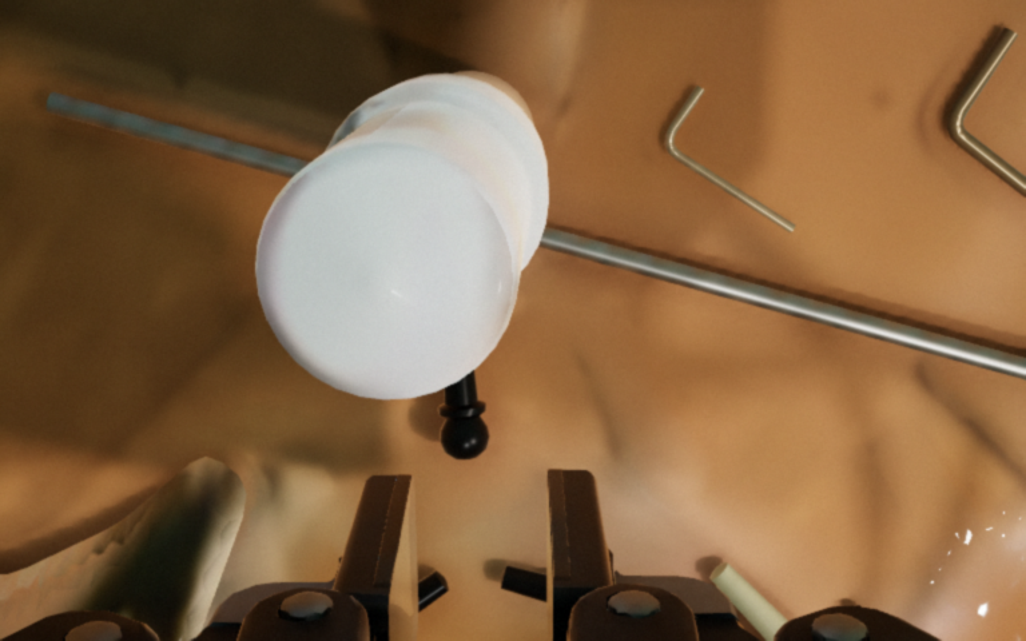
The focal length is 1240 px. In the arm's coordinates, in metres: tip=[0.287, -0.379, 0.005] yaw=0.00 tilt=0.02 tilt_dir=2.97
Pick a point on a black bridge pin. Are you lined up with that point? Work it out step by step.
Black bridge pin: pixel (454, 437)
Spot straight below the gripper: (491, 456)
Gap right in the image ≈ -0.006 m
Gap up in the image ≈ 0.006 m
Image right, in the arm's axes = (cos(yaw), sin(yaw)) = (cos(0.00), sin(0.00)) = (1.000, 0.000)
Image up, in the arm's axes = (-sin(yaw), cos(yaw)) = (0.000, 1.000)
Move = gap right × image right + gap up × image up = -0.006 × (1.000, 0.000) + 0.006 × (0.000, 1.000) = (-0.006, 0.006) m
Target = tip + move = (0.287, -0.379) + (-0.006, 0.006) = (0.281, -0.373) m
Length of the move = √((-0.006)² + 0.006²) = 0.008 m
Lined up (within 0.02 m)? 0.008 < 0.02, so yes
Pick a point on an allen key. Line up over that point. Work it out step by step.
Allen key: pixel (1013, 176)
Spot straight below the gripper: (491, 456)
Gap right in the image ≈ 0.076 m
Gap up in the image ≈ 0.045 m
Image right, in the arm's axes = (cos(yaw), sin(yaw)) = (cos(0.00), sin(0.00)) = (1.000, 0.000)
Image up, in the arm's axes = (-sin(yaw), cos(yaw)) = (0.000, 1.000)
Move = gap right × image right + gap up × image up = 0.076 × (1.000, 0.000) + 0.045 × (0.000, 1.000) = (0.076, 0.045) m
Target = tip + move = (0.287, -0.379) + (0.076, 0.045) = (0.363, -0.334) m
Length of the move = √(0.076² + 0.045²) = 0.088 m
Lined up before the move (within 0.02 m)? 0.088 ≥ 0.02, so no
